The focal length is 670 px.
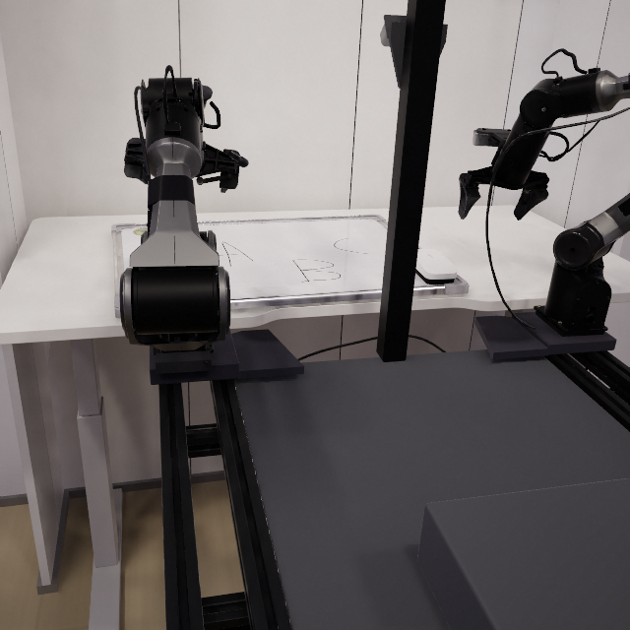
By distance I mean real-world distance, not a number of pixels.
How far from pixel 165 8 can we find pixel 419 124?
0.784 metres

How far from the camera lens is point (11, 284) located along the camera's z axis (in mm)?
1117

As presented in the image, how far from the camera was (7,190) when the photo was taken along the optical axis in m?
1.284

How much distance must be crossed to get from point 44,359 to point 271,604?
1197mm

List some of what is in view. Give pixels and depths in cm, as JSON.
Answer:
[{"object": "white eraser", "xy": [444, 271], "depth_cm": 115.5}]

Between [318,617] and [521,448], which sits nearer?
[318,617]

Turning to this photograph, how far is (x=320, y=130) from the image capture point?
1.549m

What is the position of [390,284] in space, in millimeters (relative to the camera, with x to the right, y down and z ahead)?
(105, -42, 934)

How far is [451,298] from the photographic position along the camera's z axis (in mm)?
1148

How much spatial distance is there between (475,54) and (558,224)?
0.451m

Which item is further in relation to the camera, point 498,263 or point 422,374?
point 498,263

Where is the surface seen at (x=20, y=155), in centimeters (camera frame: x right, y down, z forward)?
(-62.5, -33.9, 141.4)

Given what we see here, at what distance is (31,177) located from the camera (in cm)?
143.8

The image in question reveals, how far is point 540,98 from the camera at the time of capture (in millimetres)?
975

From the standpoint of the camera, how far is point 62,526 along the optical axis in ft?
5.410

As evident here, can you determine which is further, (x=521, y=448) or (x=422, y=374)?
(x=422, y=374)

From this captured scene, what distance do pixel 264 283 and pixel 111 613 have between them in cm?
82.0

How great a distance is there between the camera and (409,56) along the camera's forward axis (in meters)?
0.817
